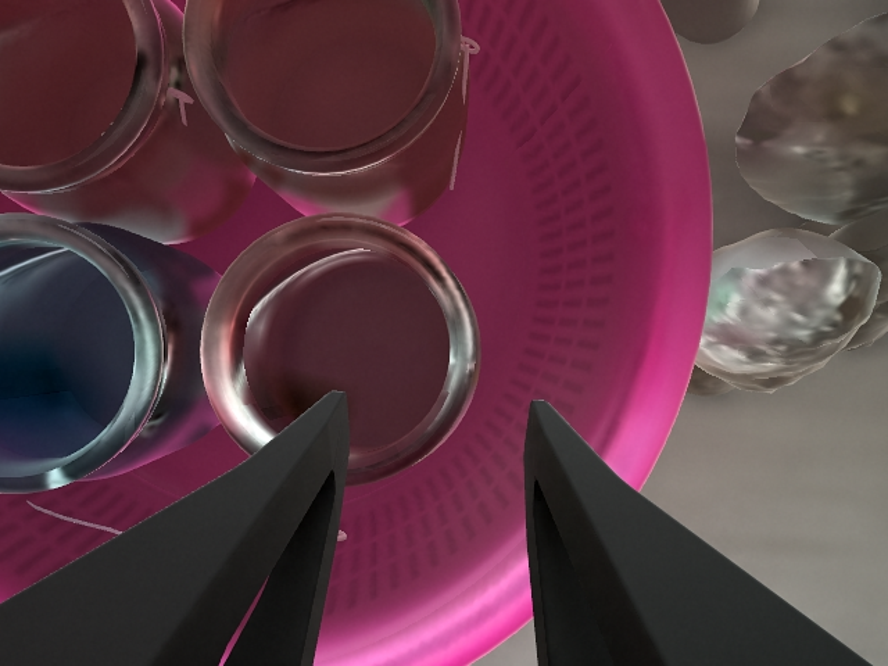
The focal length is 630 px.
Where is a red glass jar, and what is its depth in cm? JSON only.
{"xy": [258, 364], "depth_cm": 22.2}
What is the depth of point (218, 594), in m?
0.06
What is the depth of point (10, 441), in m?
0.20
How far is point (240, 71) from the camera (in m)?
0.22
